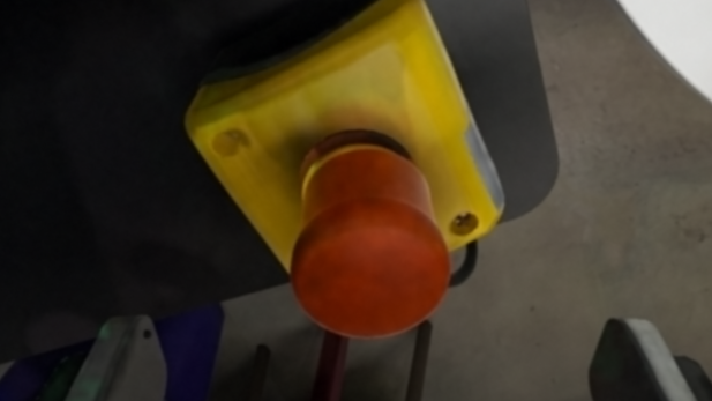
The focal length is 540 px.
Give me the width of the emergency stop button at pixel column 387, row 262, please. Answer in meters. 0.034
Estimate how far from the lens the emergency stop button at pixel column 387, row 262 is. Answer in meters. 0.117
